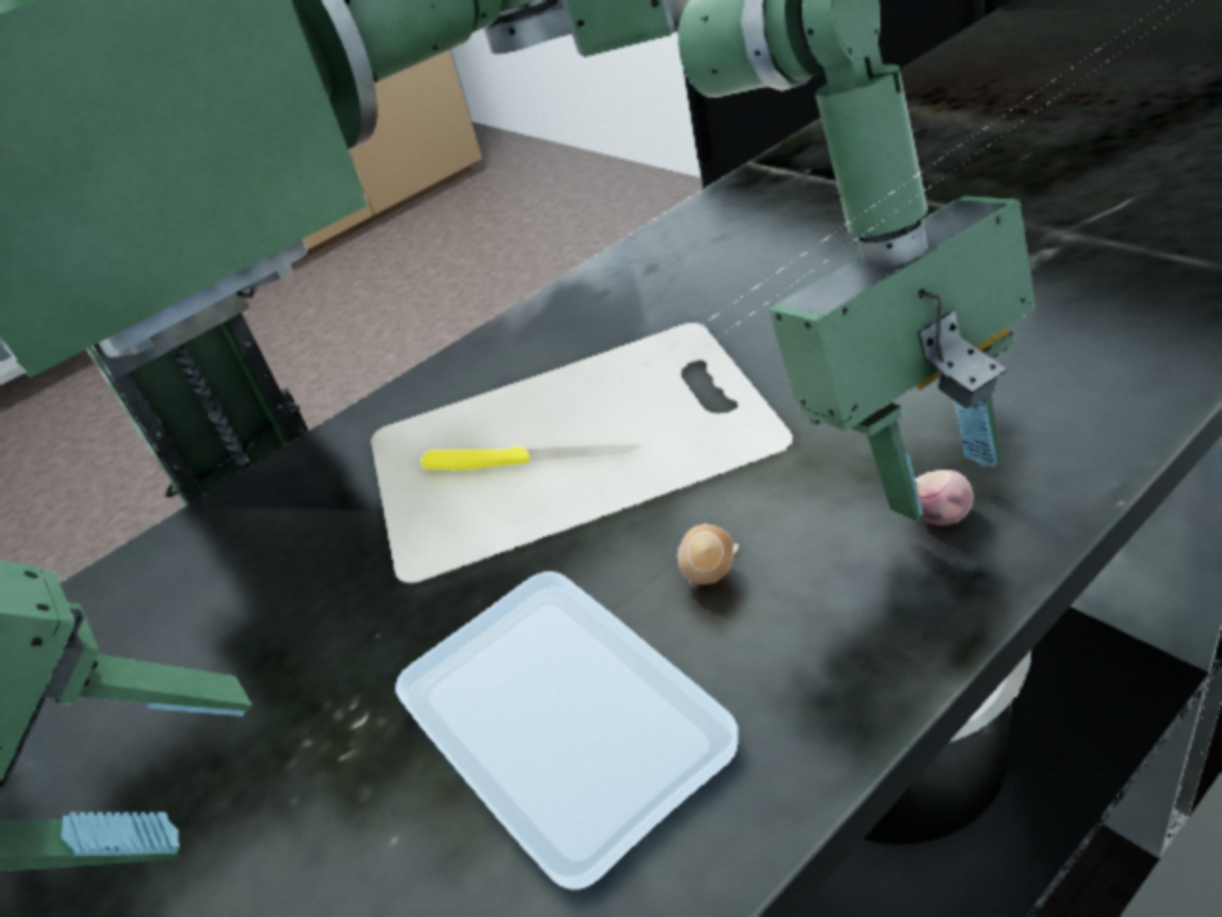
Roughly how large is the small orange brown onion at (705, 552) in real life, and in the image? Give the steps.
Real size ~ 3.9 cm
Endpoints: (705, 523), (705, 584)
Apparent size = 584 - 523 = 61 px
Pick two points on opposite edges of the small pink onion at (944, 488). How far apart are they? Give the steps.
Real size ~ 3.5 cm
Endpoints: (940, 469), (951, 523)
Apparent size = sqrt((951 - 940)**2 + (523 - 469)**2) = 55 px
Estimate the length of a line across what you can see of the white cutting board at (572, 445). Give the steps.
Real size ~ 30.9 cm
Endpoints: (384, 510), (752, 384)
Apparent size = sqrt((752 - 384)**2 + (510 - 384)**2) = 389 px
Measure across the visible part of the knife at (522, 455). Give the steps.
Real size ~ 17.0 cm
Endpoints: (420, 460), (627, 451)
Apparent size = sqrt((627 - 420)**2 + (460 - 451)**2) = 207 px
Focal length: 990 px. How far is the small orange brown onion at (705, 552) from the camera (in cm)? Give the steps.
Distance = focal length * real size / apparent size = 990 * 3.9 / 61 = 63.3 cm
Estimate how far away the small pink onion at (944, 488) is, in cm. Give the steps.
Distance = focal length * real size / apparent size = 990 * 3.5 / 55 = 63.0 cm
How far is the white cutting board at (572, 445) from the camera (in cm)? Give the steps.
Distance = focal length * real size / apparent size = 990 * 30.9 / 389 = 78.6 cm
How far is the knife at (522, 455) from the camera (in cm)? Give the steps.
Distance = focal length * real size / apparent size = 990 * 17.0 / 207 = 81.3 cm
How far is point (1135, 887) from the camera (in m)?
1.203
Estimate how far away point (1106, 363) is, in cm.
73.9
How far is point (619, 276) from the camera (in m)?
0.999
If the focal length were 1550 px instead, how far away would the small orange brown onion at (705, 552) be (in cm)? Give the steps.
Distance = focal length * real size / apparent size = 1550 * 3.9 / 61 = 99.1 cm
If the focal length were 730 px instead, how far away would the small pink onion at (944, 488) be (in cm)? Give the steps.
Distance = focal length * real size / apparent size = 730 * 3.5 / 55 = 46.5 cm
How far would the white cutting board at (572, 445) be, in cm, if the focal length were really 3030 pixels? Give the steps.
Distance = focal length * real size / apparent size = 3030 * 30.9 / 389 = 240.7 cm
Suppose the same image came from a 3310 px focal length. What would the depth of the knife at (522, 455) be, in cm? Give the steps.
Distance = focal length * real size / apparent size = 3310 * 17.0 / 207 = 271.8 cm
